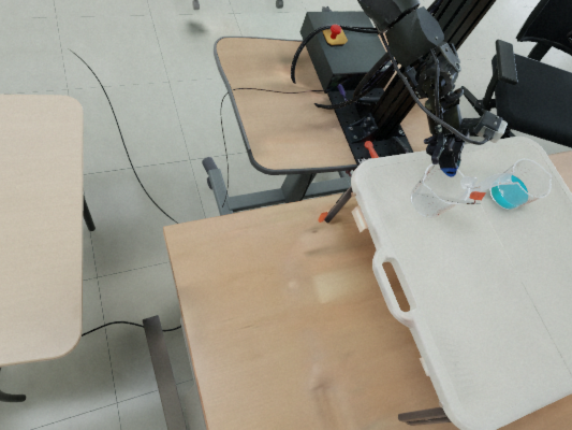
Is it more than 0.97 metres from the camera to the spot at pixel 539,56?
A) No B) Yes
B
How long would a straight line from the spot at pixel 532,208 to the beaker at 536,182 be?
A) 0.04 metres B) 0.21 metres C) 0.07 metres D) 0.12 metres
C
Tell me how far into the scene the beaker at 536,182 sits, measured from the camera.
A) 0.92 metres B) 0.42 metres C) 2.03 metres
A
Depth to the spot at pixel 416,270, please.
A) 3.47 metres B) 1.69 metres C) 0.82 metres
C
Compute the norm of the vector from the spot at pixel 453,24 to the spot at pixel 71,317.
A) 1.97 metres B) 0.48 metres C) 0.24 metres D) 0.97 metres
D
